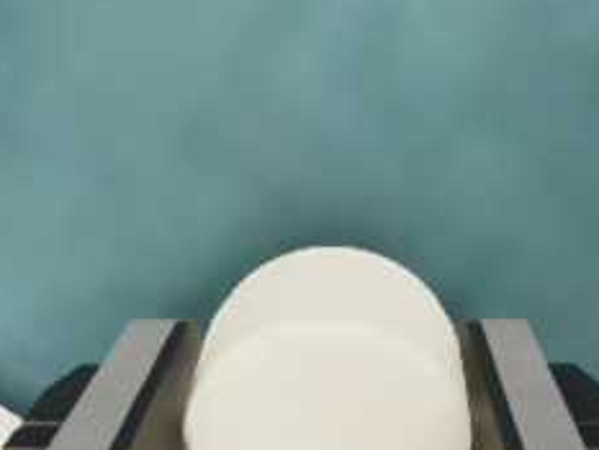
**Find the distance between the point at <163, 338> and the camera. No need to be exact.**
3 inches

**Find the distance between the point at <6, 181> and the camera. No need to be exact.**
4 inches

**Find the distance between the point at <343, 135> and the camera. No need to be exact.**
4 inches

